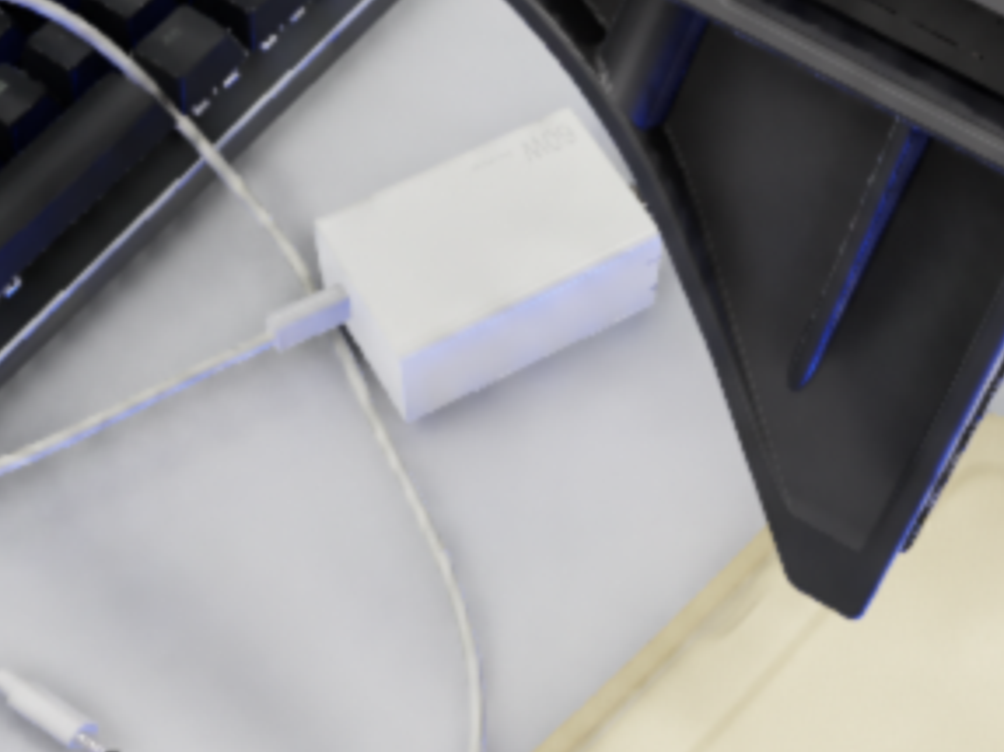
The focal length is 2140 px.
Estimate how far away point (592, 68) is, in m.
0.29
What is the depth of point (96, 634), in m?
0.46
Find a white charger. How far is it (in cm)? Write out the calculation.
Location: (435, 330)
Edges: (412, 177), (508, 374)
Apparent span = sqrt((508 - 412)^2 + (374 - 177)^2) = 219 px
True span: about 4.9 cm
Depth = focal length * true span / apparent span = 2140 * 4.9 / 219 = 47.9 cm
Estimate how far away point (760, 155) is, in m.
0.30
